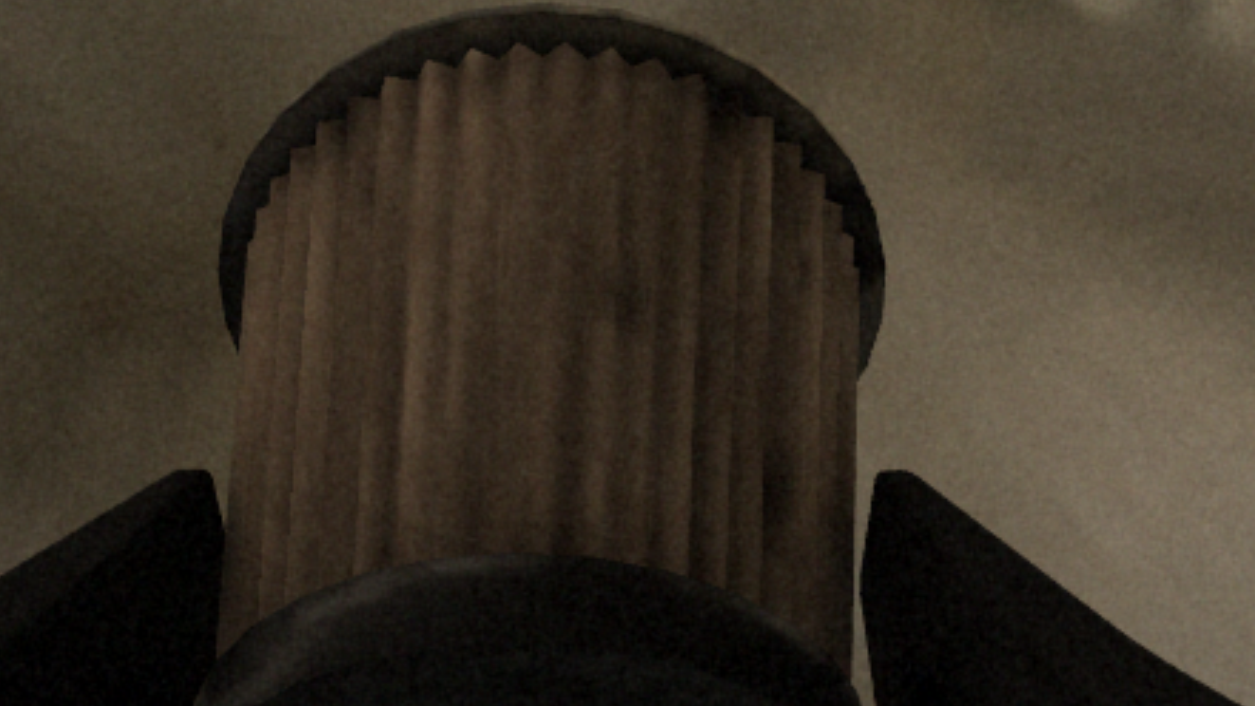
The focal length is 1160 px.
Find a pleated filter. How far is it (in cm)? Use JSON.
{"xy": [553, 576], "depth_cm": 6.9}
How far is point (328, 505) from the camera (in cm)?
7.9
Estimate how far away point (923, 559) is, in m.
0.084
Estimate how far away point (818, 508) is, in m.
0.089
